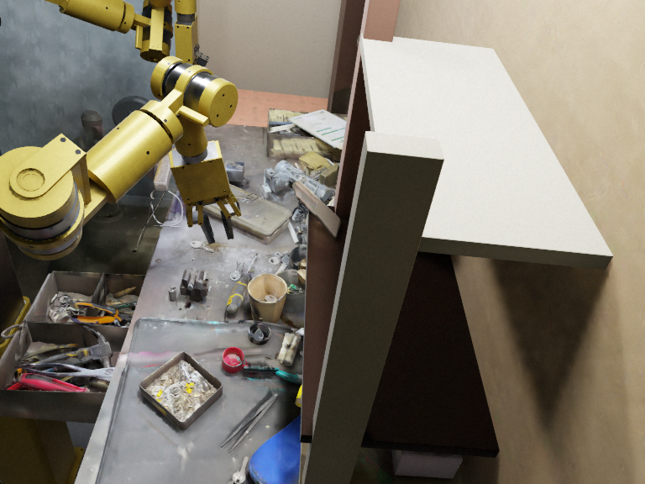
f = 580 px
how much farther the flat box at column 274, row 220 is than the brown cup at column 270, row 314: 22 cm.
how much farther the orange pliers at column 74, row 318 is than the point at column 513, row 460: 54 cm.
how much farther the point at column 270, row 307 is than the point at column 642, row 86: 64 cm.
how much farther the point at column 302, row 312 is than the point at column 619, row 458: 73 cm.
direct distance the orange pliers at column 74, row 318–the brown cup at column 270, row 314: 38 cm.
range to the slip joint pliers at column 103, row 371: 106 cm.
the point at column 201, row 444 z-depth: 88 cm.
